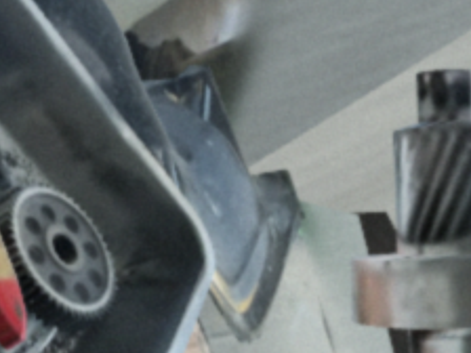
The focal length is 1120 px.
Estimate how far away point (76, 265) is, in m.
0.512
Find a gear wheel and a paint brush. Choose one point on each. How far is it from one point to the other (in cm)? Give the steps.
Gear wheel: pixel (47, 255), depth: about 49.7 cm
Paint brush: pixel (7, 309), depth: about 45.5 cm
Gap in the image plane: about 1.8 cm
Depth gap = 49.7 - 45.5 = 4.2 cm
Total distance = sqrt(gap in the image plane^2 + depth gap^2) = sqrt(1.8^2 + 4.2^2) = 4.6 cm
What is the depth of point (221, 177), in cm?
92.8
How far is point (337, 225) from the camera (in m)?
1.345
